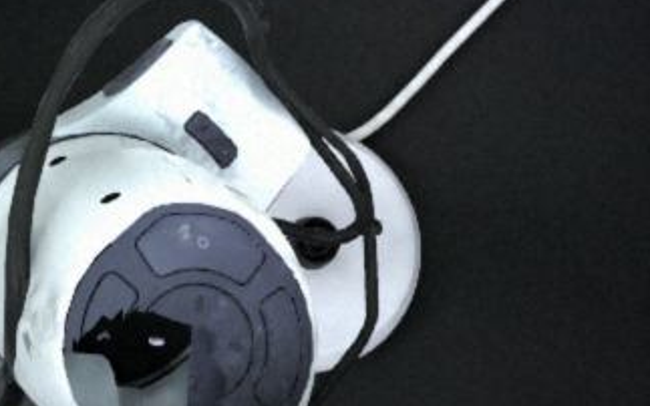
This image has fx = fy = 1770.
How far back from the lens is the spot at pixel (634, 157)?
a: 484.8 cm
b: 49.4 cm
c: 105.8 cm
d: 226.4 cm
=> c
What's the depth to the spot at pixel (339, 187)?
a: 97.1 cm
b: 197.4 cm
c: 47.8 cm
d: 401.2 cm
=> a
The spot at pixel (592, 41) is how far from the camera?
a: 106.0 cm
b: 228.3 cm
=> a
For this image, determine the depth of the spot at pixel (516, 113).
a: 158.2 cm
b: 241.2 cm
c: 103.7 cm
d: 367.7 cm
=> c
depth of the spot at pixel (518, 145)
a: 175.7 cm
b: 60.9 cm
c: 103.5 cm
=> c
Say the depth of the spot at pixel (417, 135).
a: 144.8 cm
b: 101.6 cm
=> b
